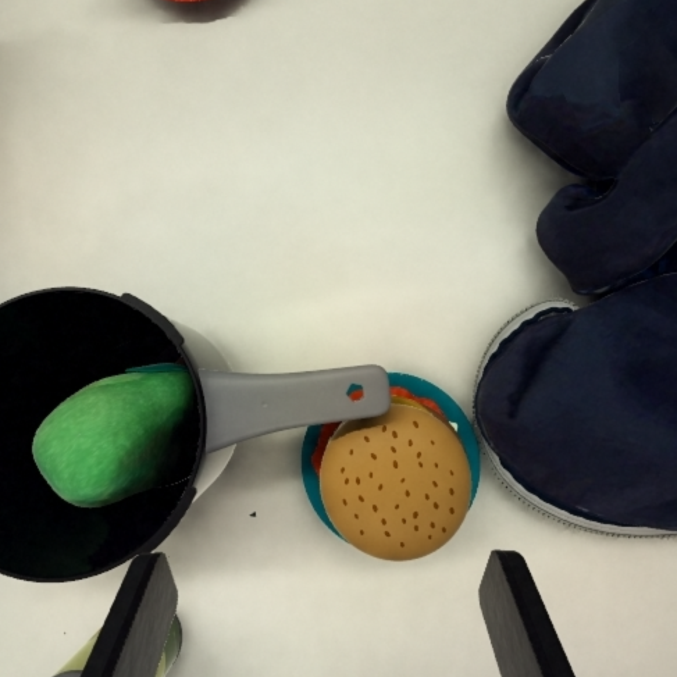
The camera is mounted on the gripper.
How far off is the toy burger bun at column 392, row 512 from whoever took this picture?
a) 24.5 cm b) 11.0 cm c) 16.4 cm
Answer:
c
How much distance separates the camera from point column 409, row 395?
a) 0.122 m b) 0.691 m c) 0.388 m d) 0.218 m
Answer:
d
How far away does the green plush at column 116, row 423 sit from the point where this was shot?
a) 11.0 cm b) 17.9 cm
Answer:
b
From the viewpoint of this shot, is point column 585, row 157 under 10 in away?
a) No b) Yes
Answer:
b
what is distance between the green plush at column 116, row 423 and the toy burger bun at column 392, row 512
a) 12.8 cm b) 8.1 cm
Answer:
a
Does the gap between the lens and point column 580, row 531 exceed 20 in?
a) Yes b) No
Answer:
b
